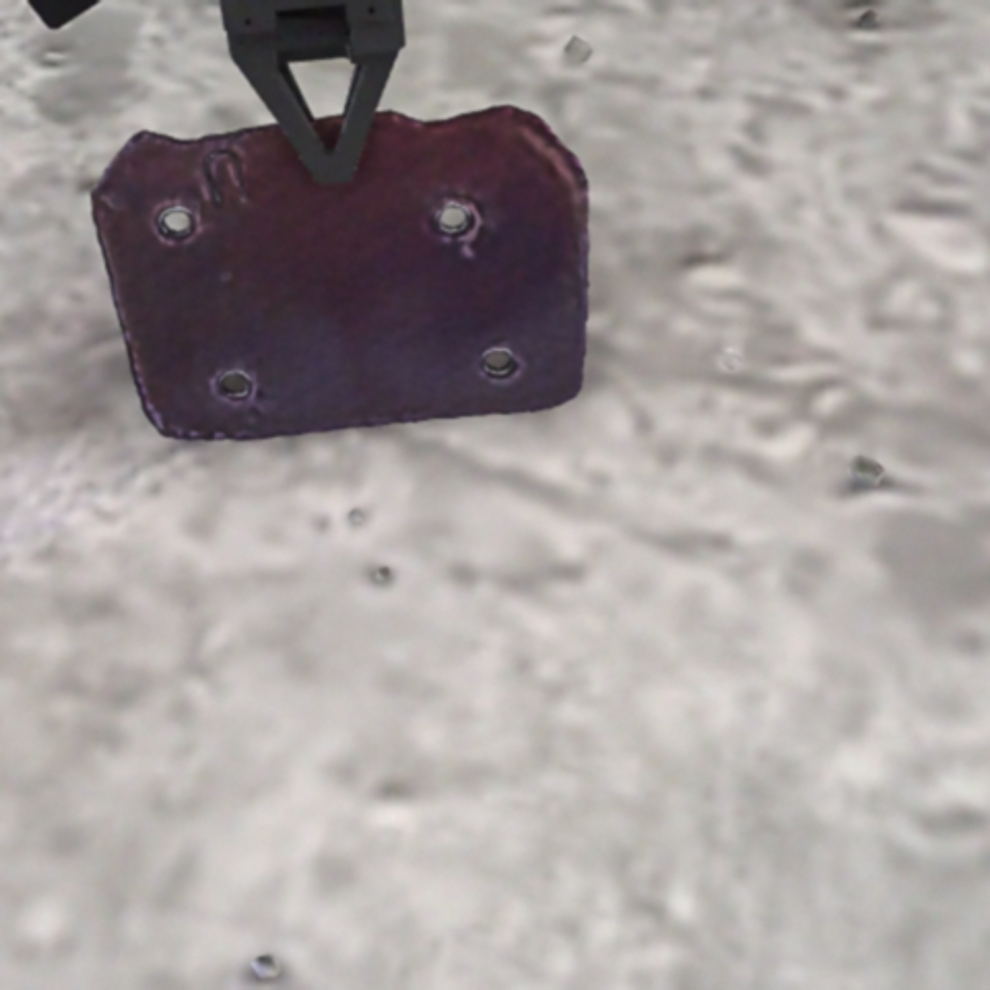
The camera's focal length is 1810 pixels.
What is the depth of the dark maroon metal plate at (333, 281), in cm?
77.6
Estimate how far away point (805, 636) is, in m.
0.75
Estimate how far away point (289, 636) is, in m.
0.77
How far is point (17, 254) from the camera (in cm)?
90.5
